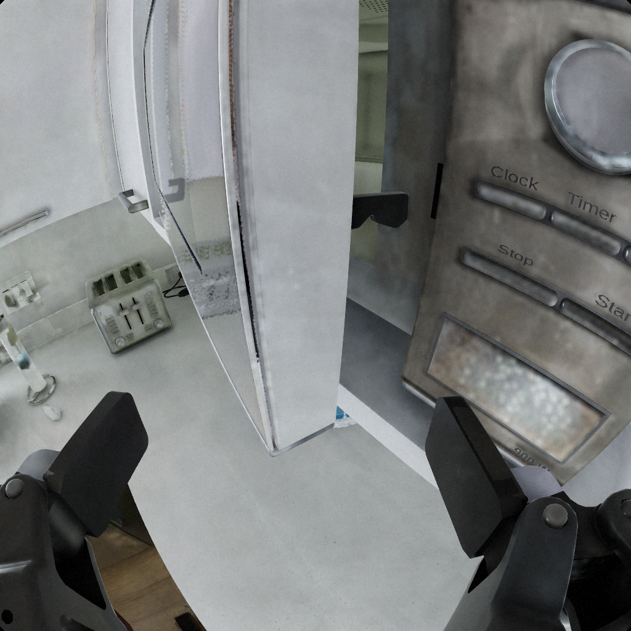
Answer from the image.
[request] Which is the closer of the two, the point at x=403, y=67 or the paper towel holder @ x=16, y=349?
[reply] The point at x=403, y=67.
[request] Any idea how far the paper towel holder @ x=16, y=349 is from the toaster @ x=135, y=290, in m?
[reply] ~0.458 metres.
[request] What's the z-distance of the toaster @ x=135, y=290 from the camera, in m?
[reply] ~0.845 metres.
[request] I need to know if the point at x=367, y=164 is closer than 0.2 metres to the camera. True or false?
[reply] False.
[request] Which is nearer to us in this shot, the point at x=405, y=18 or the point at x=81, y=98?
[reply] The point at x=405, y=18.
[request] What distance separates the point at x=168, y=38 from the camera, in m?
[reply] ~0.079 metres.
[request] Does the camera see the point at x=395, y=494 from a shorter distance than the point at x=421, y=10? True or false?
[reply] False.
